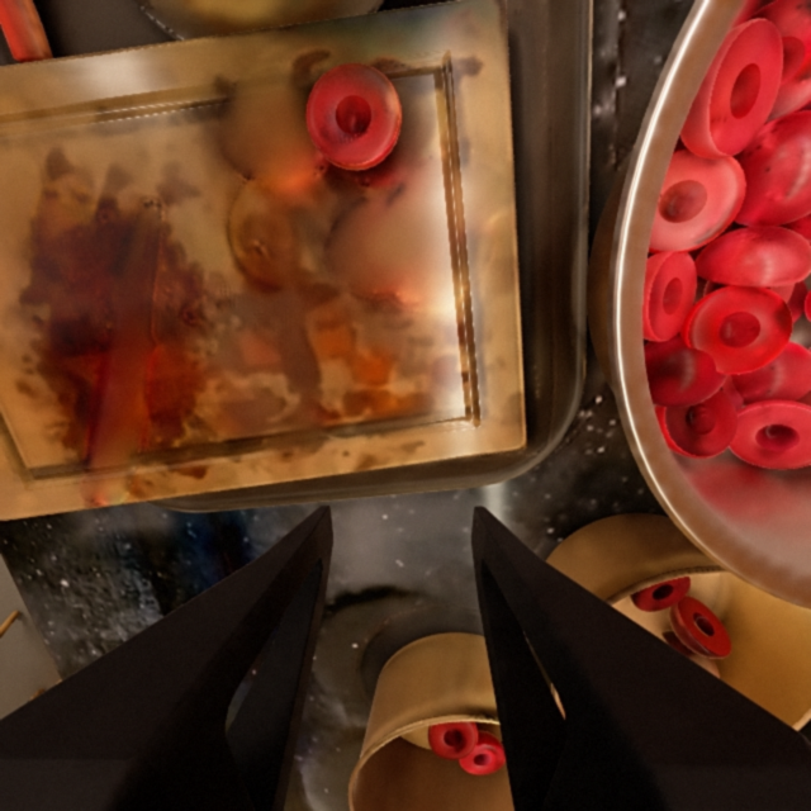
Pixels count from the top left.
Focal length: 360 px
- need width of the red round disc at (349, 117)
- about 36 mm
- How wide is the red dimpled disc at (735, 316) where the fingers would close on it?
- about 33 mm
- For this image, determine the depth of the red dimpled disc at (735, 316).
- about 135 mm
